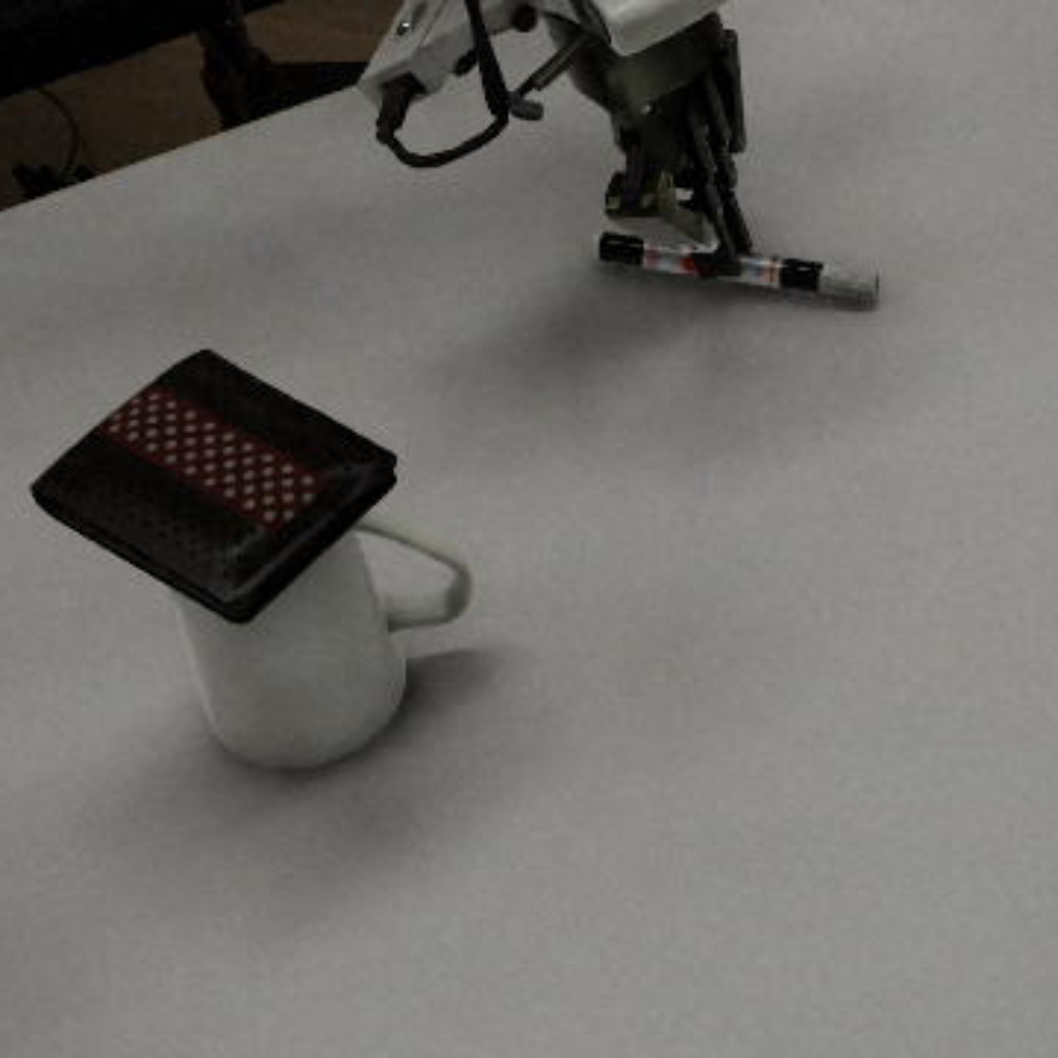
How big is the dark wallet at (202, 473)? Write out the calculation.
True span ≈ 10.3 cm
Edges: (105, 417), (328, 547)
Span in the image = sqrt((328 - 105)^2 + (547 - 417)^2) = 258 px
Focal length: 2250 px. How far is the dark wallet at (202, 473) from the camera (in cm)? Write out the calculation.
Depth = focal length * true span / span in the image = 2250 * 10.3 / 258 = 89.8 cm
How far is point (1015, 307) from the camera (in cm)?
109.6
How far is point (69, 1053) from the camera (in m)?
0.847
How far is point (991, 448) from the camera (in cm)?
103.4
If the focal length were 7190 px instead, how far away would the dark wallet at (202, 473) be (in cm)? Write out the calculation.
Depth = focal length * true span / span in the image = 7190 * 10.3 / 258 = 287.0 cm
